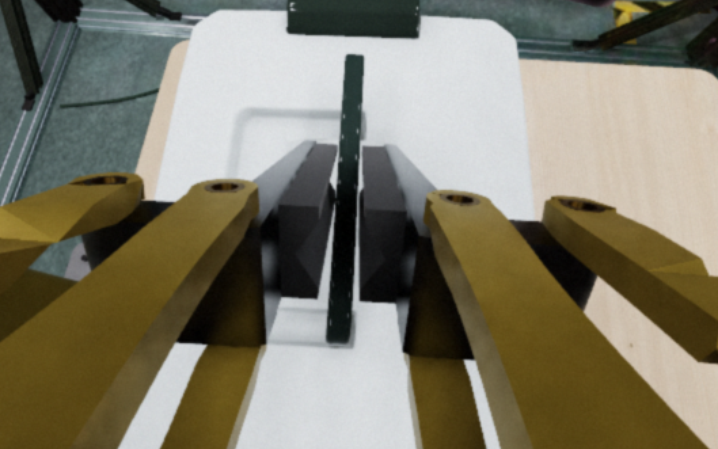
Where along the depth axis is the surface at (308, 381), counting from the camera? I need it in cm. I'd say 13.7 cm.
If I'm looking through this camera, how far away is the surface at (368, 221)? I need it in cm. 6.7 cm or so.
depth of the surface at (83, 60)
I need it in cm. About 117.6 cm.
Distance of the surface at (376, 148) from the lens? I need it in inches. The depth is 4.9 in.
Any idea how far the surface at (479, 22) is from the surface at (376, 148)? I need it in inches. Around 4.7 in, point to point.
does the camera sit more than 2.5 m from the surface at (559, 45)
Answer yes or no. no
